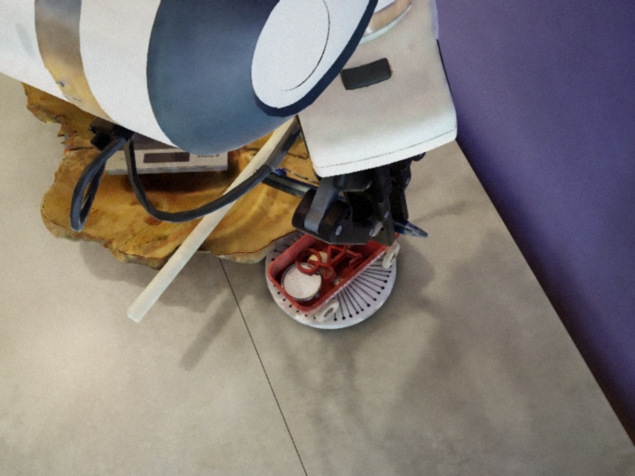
Estimate depth: the wooden spoon near [211, 221]. (Unit: meters) 0.628
Distance of point [147, 194] from the lens (meters)? 0.685
Is the small red trinket near [317, 264] out past 0.3 meters from the camera? Return a boolean. True
How far from the small red trinket near [317, 264] is point [596, 310] (meters)? 0.207
What depth does the camera see point [76, 364] at (meters)? 0.651
Tell me which of point [406, 2] and point [185, 475] is more distant from the lens. point [185, 475]
Estimate how far from the lens point [225, 173] is. (Unit: meters) 0.693
How far apart, point to point, are the wooden spoon near [211, 221] and point [225, 173] (meters)? 0.077
